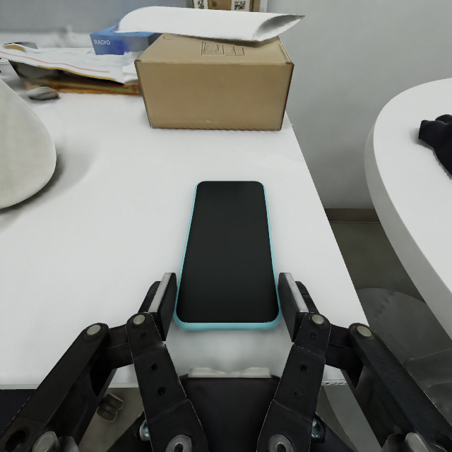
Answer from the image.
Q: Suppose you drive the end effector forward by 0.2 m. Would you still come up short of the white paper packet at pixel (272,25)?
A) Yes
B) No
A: A)
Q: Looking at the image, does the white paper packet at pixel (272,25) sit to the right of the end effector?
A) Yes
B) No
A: A)
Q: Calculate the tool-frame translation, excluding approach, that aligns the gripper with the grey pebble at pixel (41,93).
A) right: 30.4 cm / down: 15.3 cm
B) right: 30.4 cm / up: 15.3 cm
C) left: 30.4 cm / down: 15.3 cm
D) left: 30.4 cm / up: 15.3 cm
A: D)
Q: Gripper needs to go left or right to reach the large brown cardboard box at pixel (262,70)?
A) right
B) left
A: A)
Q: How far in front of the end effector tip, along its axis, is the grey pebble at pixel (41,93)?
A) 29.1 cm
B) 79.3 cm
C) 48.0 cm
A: A)
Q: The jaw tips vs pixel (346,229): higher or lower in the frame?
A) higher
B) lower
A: B)
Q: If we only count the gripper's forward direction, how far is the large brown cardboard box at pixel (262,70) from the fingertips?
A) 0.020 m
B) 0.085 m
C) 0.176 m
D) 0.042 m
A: C)
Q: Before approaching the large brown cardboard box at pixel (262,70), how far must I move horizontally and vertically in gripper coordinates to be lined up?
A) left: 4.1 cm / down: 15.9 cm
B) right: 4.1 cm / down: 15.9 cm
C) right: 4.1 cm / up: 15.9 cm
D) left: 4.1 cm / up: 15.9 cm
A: C)
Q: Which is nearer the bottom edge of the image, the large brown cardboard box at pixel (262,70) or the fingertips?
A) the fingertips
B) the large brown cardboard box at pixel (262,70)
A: A)
